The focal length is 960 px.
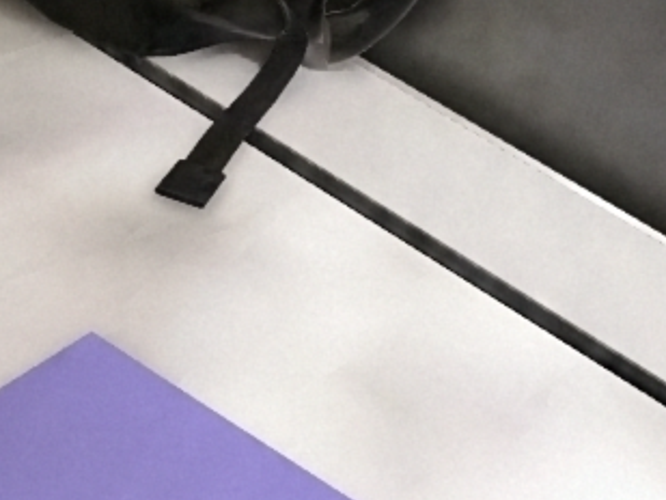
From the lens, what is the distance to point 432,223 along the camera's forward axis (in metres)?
0.66

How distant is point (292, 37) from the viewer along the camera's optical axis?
0.76m

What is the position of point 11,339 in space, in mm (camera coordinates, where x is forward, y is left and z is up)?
(520, 156, -46)

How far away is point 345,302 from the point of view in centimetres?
58.1

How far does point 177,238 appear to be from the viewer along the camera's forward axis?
0.60 m

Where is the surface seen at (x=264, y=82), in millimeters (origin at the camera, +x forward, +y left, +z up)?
(745, 46, 121)

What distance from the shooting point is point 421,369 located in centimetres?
54.6

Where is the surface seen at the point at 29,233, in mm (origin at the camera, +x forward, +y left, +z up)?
(584, 164, 7)

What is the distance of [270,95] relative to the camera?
2.421 ft

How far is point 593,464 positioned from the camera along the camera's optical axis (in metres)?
0.51

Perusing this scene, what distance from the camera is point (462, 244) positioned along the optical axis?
0.64 m

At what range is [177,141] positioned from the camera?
680mm
